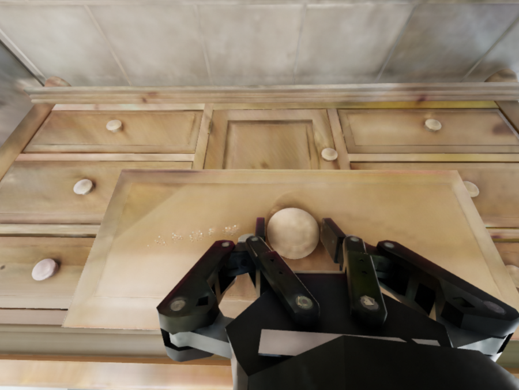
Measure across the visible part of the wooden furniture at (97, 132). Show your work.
Physical size ≈ 52.2 cm
Edges: (36, 132), (198, 132)
Size in pixels = 198 - 36 = 162 px
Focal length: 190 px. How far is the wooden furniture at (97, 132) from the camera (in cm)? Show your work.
Depth = focal length · physical size / size in pixels = 190 · 52.2 / 162 = 61.2 cm
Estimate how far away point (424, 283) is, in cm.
9.5
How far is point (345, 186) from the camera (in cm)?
20.1
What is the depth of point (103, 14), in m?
0.561
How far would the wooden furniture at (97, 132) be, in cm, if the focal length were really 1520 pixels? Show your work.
Depth = focal length · physical size / size in pixels = 1520 · 52.2 / 162 = 489.8 cm
